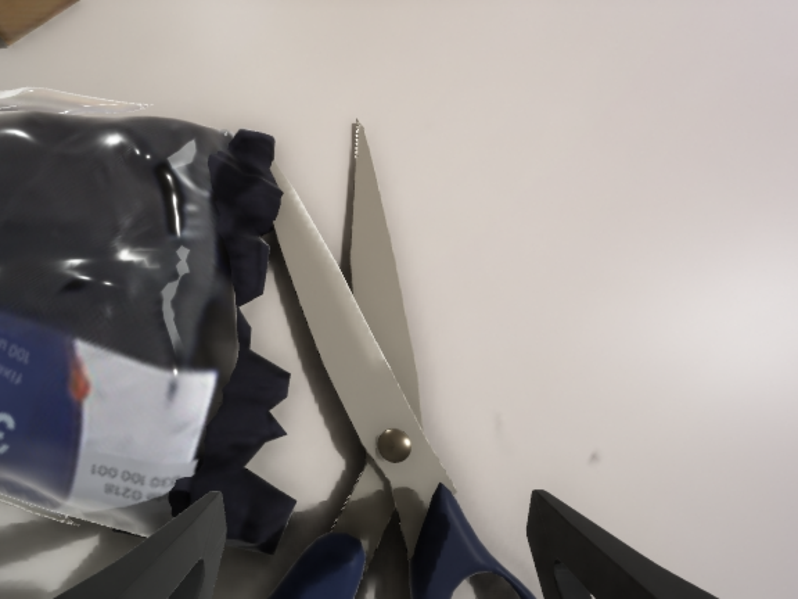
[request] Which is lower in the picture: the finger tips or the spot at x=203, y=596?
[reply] the spot at x=203, y=596
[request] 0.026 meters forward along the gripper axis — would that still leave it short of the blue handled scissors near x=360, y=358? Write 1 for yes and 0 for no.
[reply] 1
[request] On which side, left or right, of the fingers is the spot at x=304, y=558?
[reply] left
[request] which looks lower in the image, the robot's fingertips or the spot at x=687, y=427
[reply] the robot's fingertips
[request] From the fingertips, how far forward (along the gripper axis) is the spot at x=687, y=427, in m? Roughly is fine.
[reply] 0.04 meters
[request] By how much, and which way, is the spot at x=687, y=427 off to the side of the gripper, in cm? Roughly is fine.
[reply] right: 11 centimeters
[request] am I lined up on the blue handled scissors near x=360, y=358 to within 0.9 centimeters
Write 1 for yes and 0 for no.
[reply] 0
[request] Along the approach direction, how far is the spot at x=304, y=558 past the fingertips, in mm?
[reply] 11 millimeters
